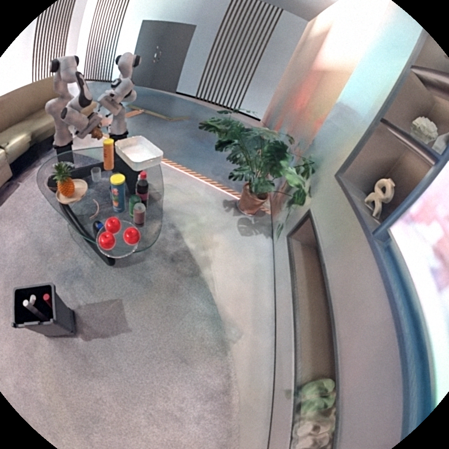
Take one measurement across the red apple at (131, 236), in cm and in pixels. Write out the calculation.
Physical span ≈ 7.5 cm
Endpoints: (131, 227), (131, 245)
Span in the image = 245 − 227 = 18 px
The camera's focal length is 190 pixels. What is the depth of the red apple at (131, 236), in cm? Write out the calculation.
Distance from the camera = focal length × physical span ÷ span in the image = 190 × 7.5 ÷ 18 = 79.2 cm
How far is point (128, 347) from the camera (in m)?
0.794
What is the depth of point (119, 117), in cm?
124.6
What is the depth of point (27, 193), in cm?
106.2
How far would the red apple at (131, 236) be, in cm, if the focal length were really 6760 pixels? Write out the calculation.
Distance from the camera = focal length × physical span ÷ span in the image = 6760 × 7.5 ÷ 18 = 2816.7 cm
